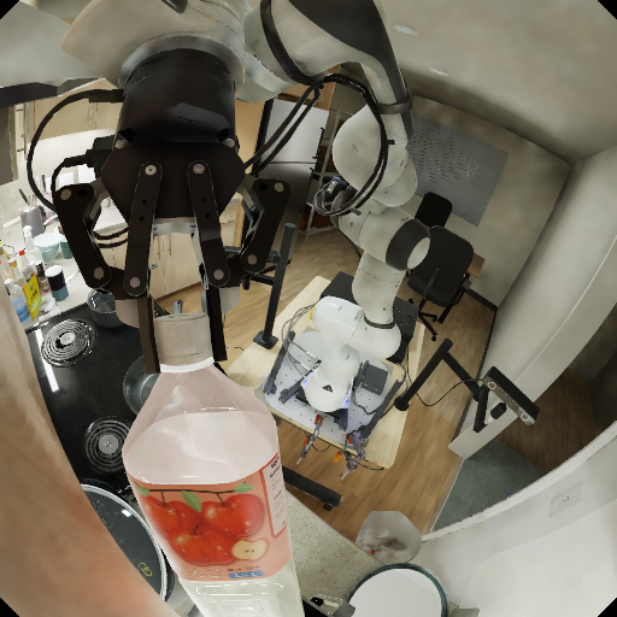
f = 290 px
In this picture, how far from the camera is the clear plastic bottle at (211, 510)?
Its depth is about 11.0 cm.
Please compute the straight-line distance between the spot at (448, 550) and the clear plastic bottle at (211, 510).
I get 119.6 cm.
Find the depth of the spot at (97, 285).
Estimated at 11.1 cm.
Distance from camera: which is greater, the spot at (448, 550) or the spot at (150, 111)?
Looks like the spot at (448, 550).
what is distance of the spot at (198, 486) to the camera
Estimated at 10.8 cm.
